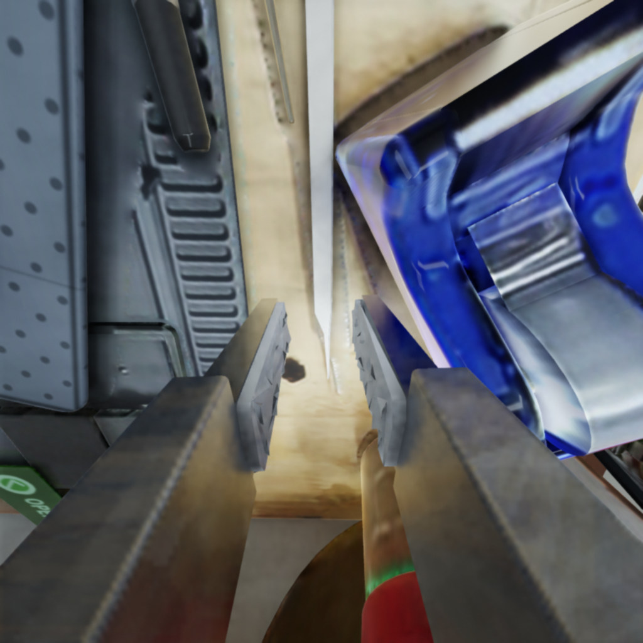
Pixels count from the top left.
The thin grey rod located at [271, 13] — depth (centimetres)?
5.5 centimetres

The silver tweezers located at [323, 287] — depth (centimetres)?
8.3 centimetres

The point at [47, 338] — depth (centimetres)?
7.8 centimetres

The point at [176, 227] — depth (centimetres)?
7.4 centimetres

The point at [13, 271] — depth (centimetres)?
6.9 centimetres

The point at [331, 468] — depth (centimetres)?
13.2 centimetres

